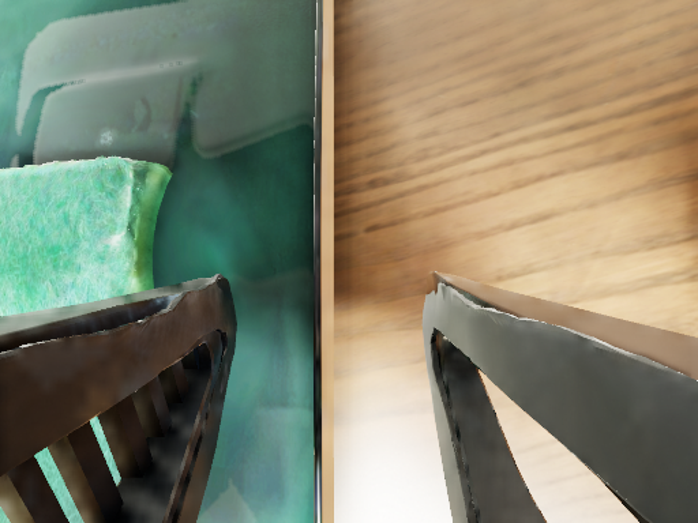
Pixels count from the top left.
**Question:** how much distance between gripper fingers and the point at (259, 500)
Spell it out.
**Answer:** seventy-five millimetres

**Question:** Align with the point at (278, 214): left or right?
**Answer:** left

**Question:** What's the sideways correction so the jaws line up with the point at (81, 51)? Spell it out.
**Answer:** left by one hundred two millimetres

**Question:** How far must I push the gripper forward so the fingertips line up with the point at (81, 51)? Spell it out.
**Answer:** one hundred three millimetres

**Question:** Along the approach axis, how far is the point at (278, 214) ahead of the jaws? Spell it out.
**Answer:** fifty-three millimetres

